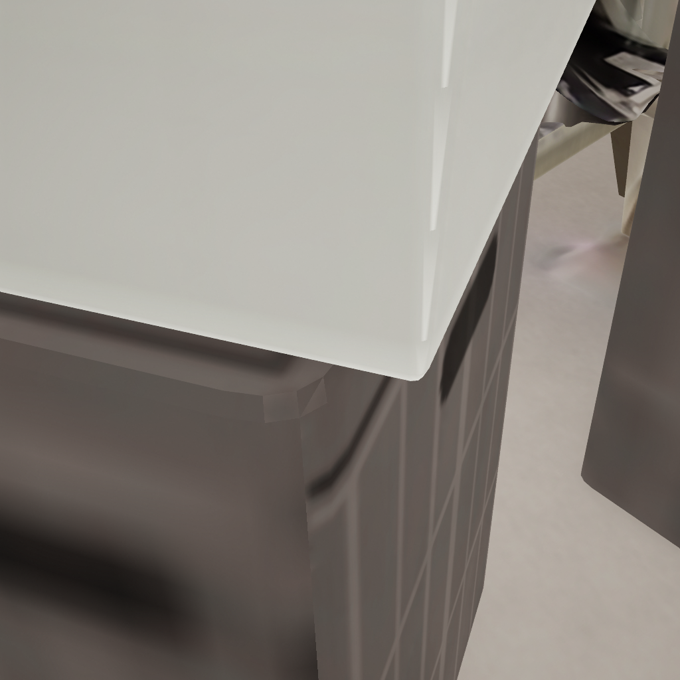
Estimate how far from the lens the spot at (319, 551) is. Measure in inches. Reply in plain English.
The spot at (319, 551) sits about 8.3 inches away.

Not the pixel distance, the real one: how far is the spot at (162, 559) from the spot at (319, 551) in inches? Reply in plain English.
Looks like 1.7 inches.

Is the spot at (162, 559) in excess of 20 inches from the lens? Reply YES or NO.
NO.

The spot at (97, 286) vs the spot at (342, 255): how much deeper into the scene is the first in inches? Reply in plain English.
The gap is 1.2 inches.

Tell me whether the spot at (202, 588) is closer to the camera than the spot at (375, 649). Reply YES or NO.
YES.

